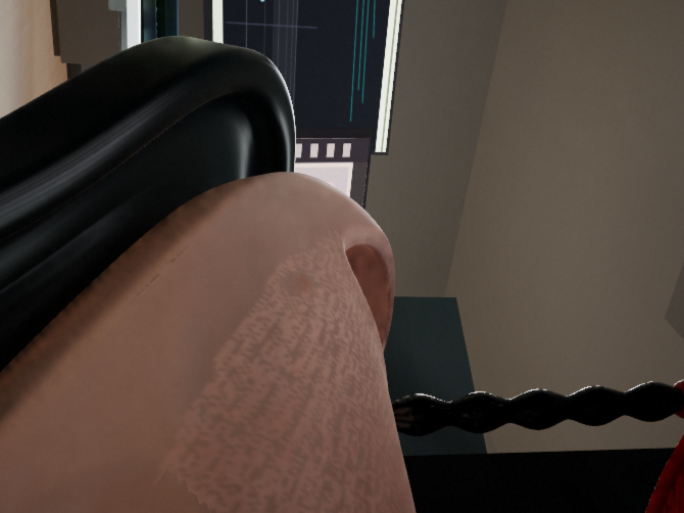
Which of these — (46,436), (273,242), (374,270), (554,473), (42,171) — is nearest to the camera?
(46,436)

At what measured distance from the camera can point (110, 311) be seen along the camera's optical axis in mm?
144

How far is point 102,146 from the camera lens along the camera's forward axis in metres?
0.164

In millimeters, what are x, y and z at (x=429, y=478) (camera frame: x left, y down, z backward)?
(-205, 521, -1898)

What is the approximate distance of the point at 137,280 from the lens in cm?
15.2

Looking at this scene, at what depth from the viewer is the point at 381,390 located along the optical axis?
0.578 feet

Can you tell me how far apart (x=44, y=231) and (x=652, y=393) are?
0.792 feet

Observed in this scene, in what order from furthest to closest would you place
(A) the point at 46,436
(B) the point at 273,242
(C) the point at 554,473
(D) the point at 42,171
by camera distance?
1. (C) the point at 554,473
2. (B) the point at 273,242
3. (D) the point at 42,171
4. (A) the point at 46,436

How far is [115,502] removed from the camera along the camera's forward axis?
121mm

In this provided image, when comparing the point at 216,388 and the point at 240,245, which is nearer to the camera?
the point at 216,388

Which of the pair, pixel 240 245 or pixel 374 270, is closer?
pixel 240 245

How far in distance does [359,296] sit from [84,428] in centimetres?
7.9

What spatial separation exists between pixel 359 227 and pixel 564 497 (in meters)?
1.886

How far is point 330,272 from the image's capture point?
0.595ft

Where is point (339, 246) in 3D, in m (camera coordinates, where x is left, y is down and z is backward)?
(0.001, -0.002, -0.193)

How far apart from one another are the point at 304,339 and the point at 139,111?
0.200ft

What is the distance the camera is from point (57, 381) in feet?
0.429

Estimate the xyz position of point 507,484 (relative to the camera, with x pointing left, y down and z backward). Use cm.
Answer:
(-39.3, 54.1, -192.0)

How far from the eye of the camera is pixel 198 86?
0.192m

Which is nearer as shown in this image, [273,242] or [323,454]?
[323,454]

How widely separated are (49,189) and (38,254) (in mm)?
26

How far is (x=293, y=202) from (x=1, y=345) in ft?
0.234

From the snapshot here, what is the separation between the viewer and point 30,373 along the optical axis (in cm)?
13.2
